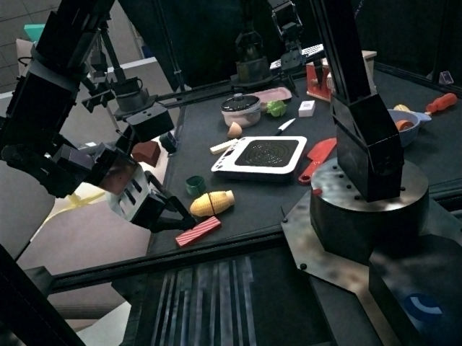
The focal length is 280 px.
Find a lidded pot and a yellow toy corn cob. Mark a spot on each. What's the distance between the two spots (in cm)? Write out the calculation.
Lidded pot: at (253, 114), depth ≈ 78.5 cm
Yellow toy corn cob: at (223, 201), depth ≈ 49.4 cm
Offset across the image ≈ 22.5 cm
Depth offset = 78.5 - 49.4 = 29.1 cm
Distance = √(offset across the image² + depth offset²) = √(22.5² + 29.1²) = 36.8 cm
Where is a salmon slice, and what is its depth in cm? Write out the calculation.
Location: (182, 240)
Edges: (178, 244), (219, 221)
Apparent size = √((219 - 178)² + (244 - 221)²) = 47 px
True size ≈ 7.6 cm
Distance = focal length · true size / apparent size = 280 · 7.6 / 47 = 45.3 cm
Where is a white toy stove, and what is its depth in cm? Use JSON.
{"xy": [272, 167], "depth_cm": 54.1}
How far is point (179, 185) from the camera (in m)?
0.624
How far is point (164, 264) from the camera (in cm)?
42.5
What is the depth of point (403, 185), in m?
0.308
